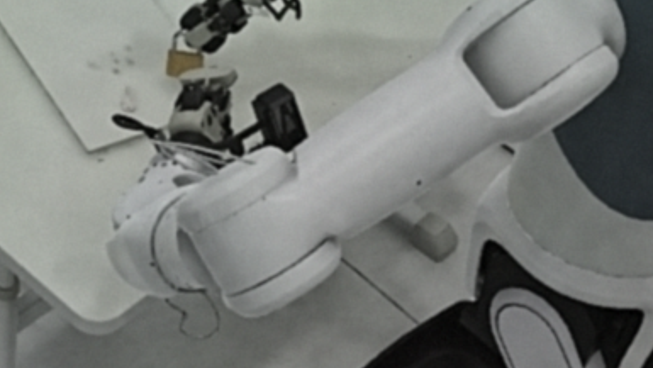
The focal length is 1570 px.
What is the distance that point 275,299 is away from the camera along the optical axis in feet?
4.014

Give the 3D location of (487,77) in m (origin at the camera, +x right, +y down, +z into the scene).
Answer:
(0.135, -0.090, 1.318)

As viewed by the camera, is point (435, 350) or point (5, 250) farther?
point (435, 350)

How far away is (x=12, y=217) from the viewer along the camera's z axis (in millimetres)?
1784

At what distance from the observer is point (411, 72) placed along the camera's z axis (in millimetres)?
1294

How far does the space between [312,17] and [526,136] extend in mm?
815

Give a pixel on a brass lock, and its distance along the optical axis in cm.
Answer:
(189,60), 191.0 cm

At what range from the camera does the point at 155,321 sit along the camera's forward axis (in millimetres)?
2482

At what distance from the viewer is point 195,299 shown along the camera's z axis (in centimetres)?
252.4

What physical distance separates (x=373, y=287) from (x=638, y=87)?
48.40 inches

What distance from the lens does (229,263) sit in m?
1.225

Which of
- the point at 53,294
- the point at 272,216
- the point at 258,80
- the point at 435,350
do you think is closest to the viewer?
the point at 272,216

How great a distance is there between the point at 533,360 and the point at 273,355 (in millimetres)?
774

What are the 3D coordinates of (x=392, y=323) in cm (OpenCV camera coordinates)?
(10.7, 22.5, 255.1)

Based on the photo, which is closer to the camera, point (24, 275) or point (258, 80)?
point (24, 275)

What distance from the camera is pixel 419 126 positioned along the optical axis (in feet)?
4.117

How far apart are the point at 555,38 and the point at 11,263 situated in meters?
0.740

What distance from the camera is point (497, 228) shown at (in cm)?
170.2
